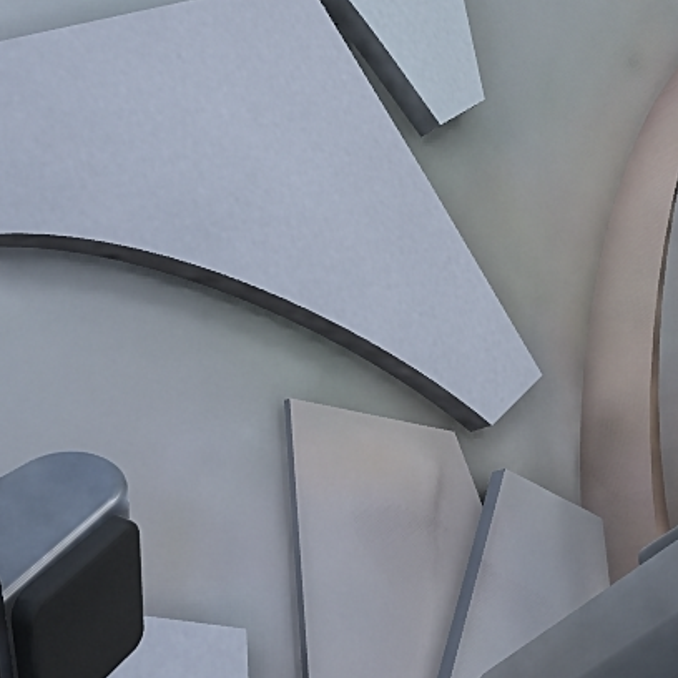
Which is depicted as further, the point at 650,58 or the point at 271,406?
the point at 650,58

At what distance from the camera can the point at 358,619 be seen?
1.050 feet

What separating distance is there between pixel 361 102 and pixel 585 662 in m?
0.327

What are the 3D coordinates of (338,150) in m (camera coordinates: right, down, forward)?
(0.000, -0.056, 0.355)

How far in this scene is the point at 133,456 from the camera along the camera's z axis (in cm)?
29.8

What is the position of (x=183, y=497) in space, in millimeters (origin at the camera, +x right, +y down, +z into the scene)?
(-40, 41, 303)

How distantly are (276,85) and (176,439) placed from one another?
111 millimetres

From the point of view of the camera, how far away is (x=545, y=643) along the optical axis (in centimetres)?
6.4

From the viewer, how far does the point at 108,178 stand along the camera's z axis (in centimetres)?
30.5

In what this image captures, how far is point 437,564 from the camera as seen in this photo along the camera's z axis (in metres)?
0.342

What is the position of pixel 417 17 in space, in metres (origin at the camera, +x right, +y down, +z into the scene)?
(0.026, -0.105, 0.392)

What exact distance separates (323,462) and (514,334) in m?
0.086

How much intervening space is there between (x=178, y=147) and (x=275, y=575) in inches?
4.67

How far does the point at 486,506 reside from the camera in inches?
14.06

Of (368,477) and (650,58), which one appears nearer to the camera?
(368,477)

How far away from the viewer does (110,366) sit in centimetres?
30.1

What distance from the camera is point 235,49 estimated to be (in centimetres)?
34.2

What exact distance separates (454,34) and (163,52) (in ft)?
0.381

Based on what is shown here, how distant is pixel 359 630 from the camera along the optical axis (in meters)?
0.319

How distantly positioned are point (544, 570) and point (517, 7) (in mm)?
211
